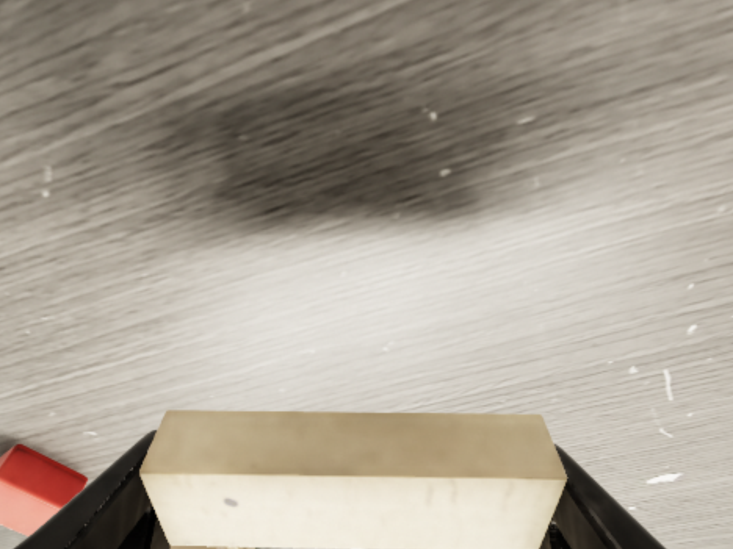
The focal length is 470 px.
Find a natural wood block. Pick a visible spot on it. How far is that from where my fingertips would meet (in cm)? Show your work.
Where the fingertips would meet: pixel (352, 459), depth ≈ 10.1 cm
Natural wood block: pixel (234, 479), depth ≈ 8.3 cm
Ahead = object depth - fingertip depth = 8.3 - 10.1 = -1.8 cm
Right of the fingertips ≈ -2.1 cm
Down from the fingertips ≈ -0.2 cm
Distance = sqrt(ahead^2 + right^2 + down^2) = sqrt((-1.8)^2 + (-2.1)^2 + (-0.2)^2) = 2.8 cm
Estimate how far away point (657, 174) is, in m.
0.118
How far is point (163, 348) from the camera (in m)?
0.151
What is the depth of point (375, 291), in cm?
13.8
